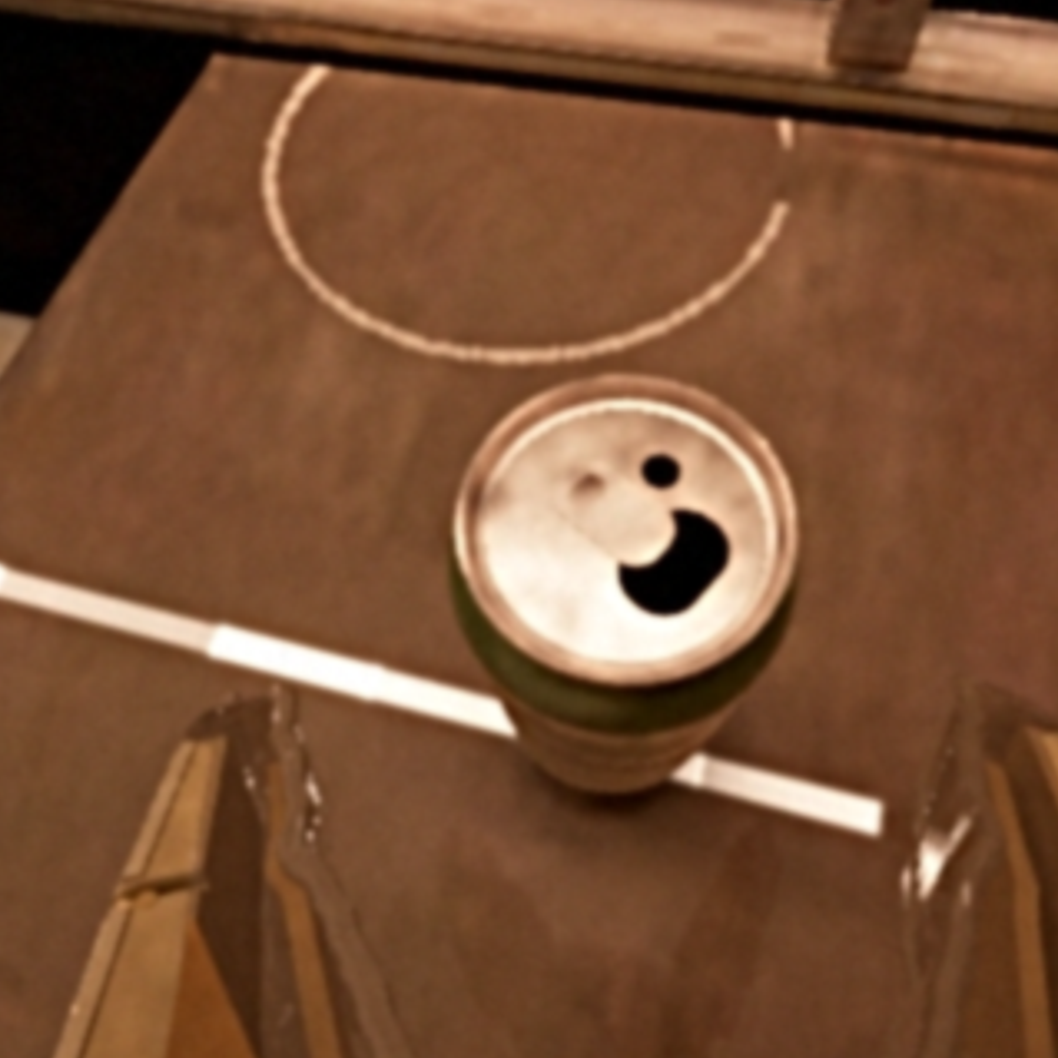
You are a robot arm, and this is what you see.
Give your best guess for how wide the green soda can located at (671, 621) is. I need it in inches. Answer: 2.4
